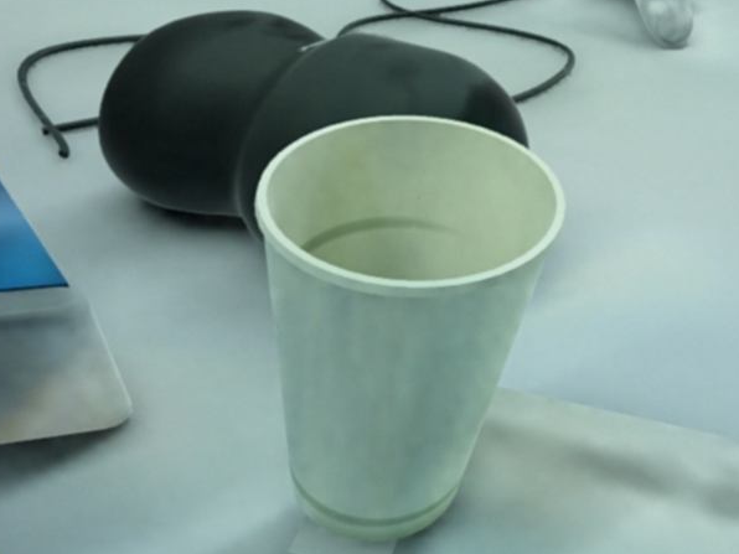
Depth reading at the white paper cup at 419,291?
a. 32.8 inches b. 19.1 inches c. 11.1 inches d. 6.5 inches
d
Depth reading at the point at 340,389?
a. 4.4 inches b. 21.1 inches c. 12.5 inches d. 7.4 inches
d
Depth reading at the point at 304,459?
a. 8.4 inches b. 3.4 inches c. 5.4 inches
a
